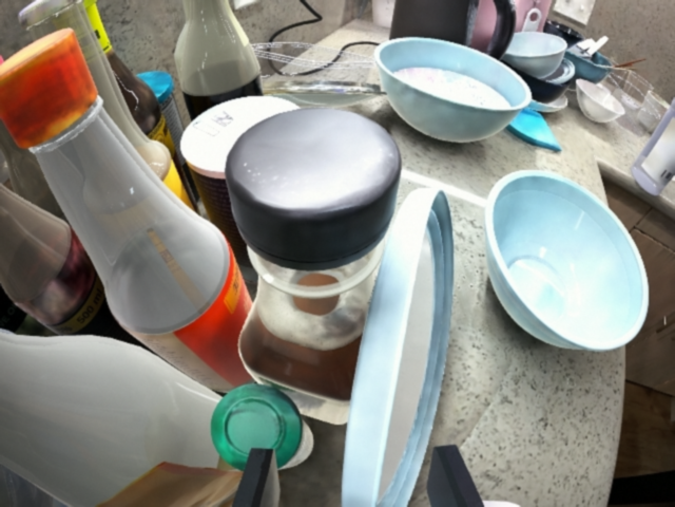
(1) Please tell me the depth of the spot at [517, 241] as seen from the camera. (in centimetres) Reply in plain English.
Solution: The camera is separated from the spot at [517, 241] by 31.2 centimetres.
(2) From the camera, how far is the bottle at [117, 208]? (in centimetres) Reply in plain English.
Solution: From the lens, the bottle at [117, 208] is about 9.0 centimetres away.
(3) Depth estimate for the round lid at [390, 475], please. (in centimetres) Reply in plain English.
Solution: The depth of the round lid at [390, 475] is 16.1 centimetres.
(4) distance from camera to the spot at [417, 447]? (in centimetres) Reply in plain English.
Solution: As far as I can tell, the spot at [417, 447] is 20.7 centimetres from the camera.
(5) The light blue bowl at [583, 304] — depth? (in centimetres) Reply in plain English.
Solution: As far as I can tell, the light blue bowl at [583, 304] is 27.0 centimetres from the camera.
